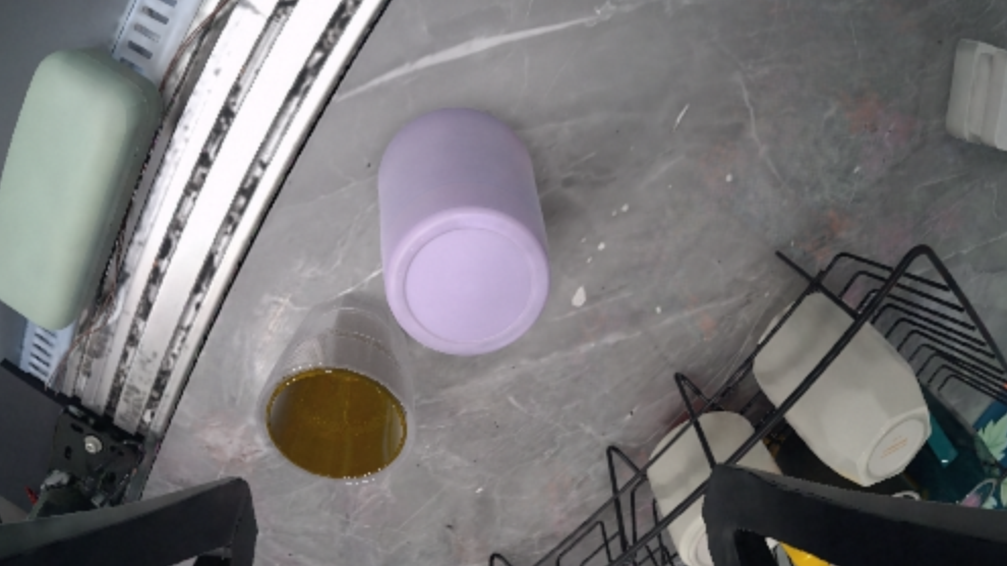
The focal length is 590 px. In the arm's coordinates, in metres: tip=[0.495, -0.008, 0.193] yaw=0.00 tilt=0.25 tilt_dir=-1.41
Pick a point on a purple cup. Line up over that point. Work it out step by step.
Purple cup: at (446, 180)
Spot straight below the gripper: (459, 269)
Offset right in the image ≈ -0.004 m
Offset up in the image ≈ 0.026 m
Image right, in the arm's axes = (cos(yaw), sin(yaw)) = (cos(0.00), sin(0.00)) = (1.000, 0.000)
Image up, in the arm's axes = (-sin(yaw), cos(yaw)) = (0.000, 1.000)
Move = offset right × image right + offset up × image up = -0.004 × (1.000, 0.000) + 0.026 × (0.000, 1.000) = (-0.004, 0.026) m
Goal = tip + move = (0.495, -0.008) + (-0.004, 0.026) = (0.491, 0.018) m
Length of the move = √((-0.004)² + 0.026²) = 0.026 m
Lined up before moving (within 0.02 m)? 0.026 ≥ 0.02, so no
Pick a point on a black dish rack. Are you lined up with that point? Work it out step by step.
Black dish rack: at (625, 550)
Spot straight below the gripper: (459, 269)
Offset right in the image ≈ 0.097 m
Offset up in the image ≈ -0.190 m
Image right, in the arm's axes = (cos(yaw), sin(yaw)) = (cos(0.00), sin(0.00)) = (1.000, 0.000)
Image up, in the arm's axes = (-sin(yaw), cos(yaw)) = (0.000, 1.000)
Move = offset right × image right + offset up × image up = 0.097 × (1.000, 0.000) + (-0.190) × (0.000, 1.000) = (0.097, -0.190) m
Goal = tip + move = (0.495, -0.008) + (0.097, -0.190) = (0.592, -0.198) m
Length of the move = √(0.097² + (-0.190)²) = 0.213 m
Lined up (within 0.02 m)? 0.213 ≥ 0.02, so no
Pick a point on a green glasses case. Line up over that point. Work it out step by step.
Green glasses case: at (60, 206)
Spot straight below the gripper: (459, 269)
Offset right in the image ≈ -0.213 m
Offset up in the image ≈ 0.006 m
Image right, in the arm's axes = (cos(yaw), sin(yaw)) = (cos(0.00), sin(0.00)) = (1.000, 0.000)
Image up, in the arm's axes = (-sin(yaw), cos(yaw)) = (0.000, 1.000)
Move = offset right × image right + offset up × image up = -0.213 × (1.000, 0.000) + 0.006 × (0.000, 1.000) = (-0.213, 0.006) m
Goal = tip + move = (0.495, -0.008) + (-0.213, 0.006) = (0.282, -0.002) m
Length of the move = √((-0.213)² + 0.006²) = 0.213 m
Lined up before moving (within 0.02 m)? 0.213 ≥ 0.02, so no
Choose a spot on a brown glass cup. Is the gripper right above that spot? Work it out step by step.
Brown glass cup: at (324, 426)
Spot straight below the gripper: (459, 269)
Offset right in the image ≈ -0.076 m
Offset up in the image ≈ -0.135 m
Image right, in the arm's axes = (cos(yaw), sin(yaw)) = (cos(0.00), sin(0.00)) = (1.000, 0.000)
Image up, in the arm's axes = (-sin(yaw), cos(yaw)) = (0.000, 1.000)
Move = offset right × image right + offset up × image up = -0.076 × (1.000, 0.000) + (-0.135) × (0.000, 1.000) = (-0.076, -0.135) m
Goal = tip + move = (0.495, -0.008) + (-0.076, -0.135) = (0.419, -0.143) m
Length of the move = √((-0.076)² + (-0.135)²) = 0.155 m
Lined up (within 0.02 m)? 0.155 ≥ 0.02, so no
